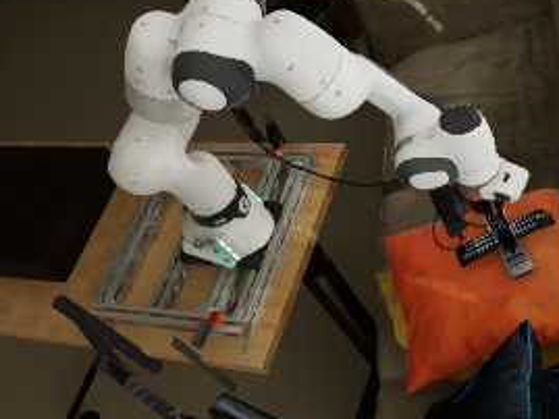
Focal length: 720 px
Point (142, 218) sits 1.86 m from the camera.
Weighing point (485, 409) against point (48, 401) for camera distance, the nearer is point (485, 409).
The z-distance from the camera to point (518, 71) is 2.02 m.
